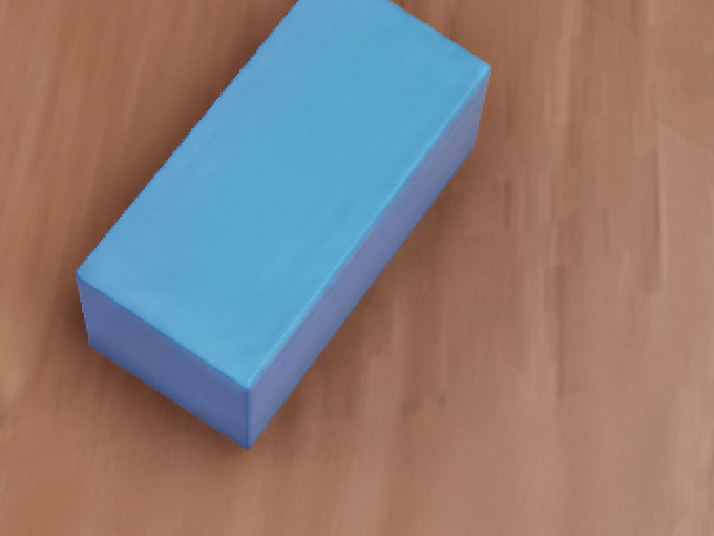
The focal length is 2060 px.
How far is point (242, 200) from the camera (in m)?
0.282
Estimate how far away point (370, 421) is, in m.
0.302
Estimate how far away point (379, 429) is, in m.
0.301
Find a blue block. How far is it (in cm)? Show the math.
Location: (307, 152)
Edges: (147, 382), (419, 19)
Span in the image = √((419 - 147)² + (382 - 19)²) = 454 px
Actual span ≈ 6.4 cm
Depth = focal length × actual span / span in the image = 2060 × 6.4 / 454 = 29.0 cm
